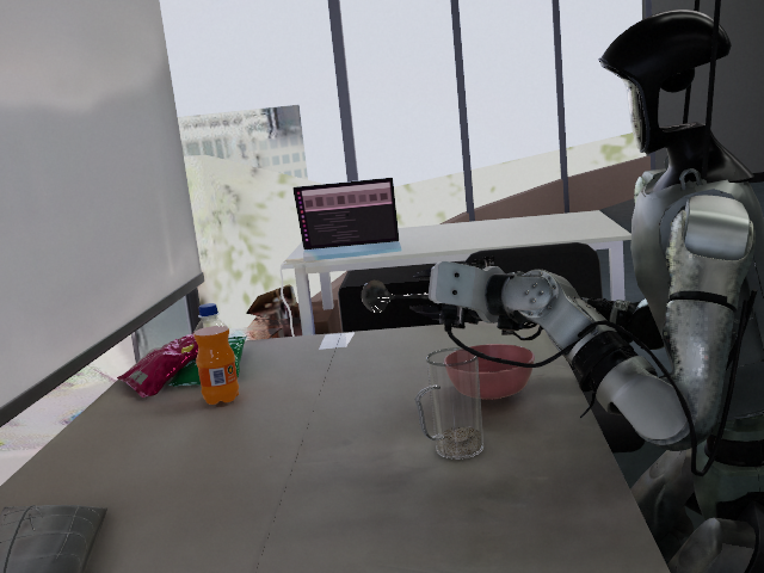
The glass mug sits 101.8 centimetres from the camera.
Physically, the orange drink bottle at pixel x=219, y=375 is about 13.5 centimetres in length.
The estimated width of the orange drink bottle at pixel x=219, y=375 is 6.1 centimetres.
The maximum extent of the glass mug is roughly 13.7 centimetres.
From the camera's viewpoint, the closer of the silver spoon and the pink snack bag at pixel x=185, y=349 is the silver spoon.
